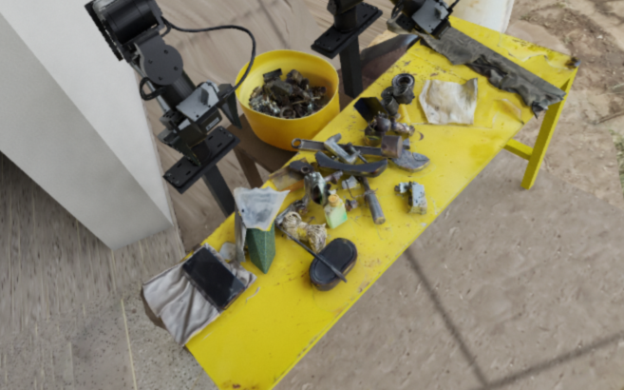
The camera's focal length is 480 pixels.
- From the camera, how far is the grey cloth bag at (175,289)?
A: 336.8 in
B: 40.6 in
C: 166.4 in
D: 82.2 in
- B: 40.6 in
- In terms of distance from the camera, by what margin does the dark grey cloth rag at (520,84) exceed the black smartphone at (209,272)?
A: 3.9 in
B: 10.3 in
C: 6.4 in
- C: 6.4 in
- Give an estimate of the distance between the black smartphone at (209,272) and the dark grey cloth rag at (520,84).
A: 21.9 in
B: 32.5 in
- B: 32.5 in
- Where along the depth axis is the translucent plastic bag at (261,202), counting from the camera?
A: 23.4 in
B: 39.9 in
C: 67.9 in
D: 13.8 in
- B: 39.9 in
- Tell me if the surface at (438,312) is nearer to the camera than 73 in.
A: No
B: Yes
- B: Yes
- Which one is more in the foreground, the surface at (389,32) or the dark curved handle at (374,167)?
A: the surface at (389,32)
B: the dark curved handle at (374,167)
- B: the dark curved handle at (374,167)
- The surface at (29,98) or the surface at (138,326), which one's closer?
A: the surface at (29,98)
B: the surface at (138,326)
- A: the surface at (29,98)
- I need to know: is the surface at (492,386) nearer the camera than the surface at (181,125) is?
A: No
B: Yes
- A: No
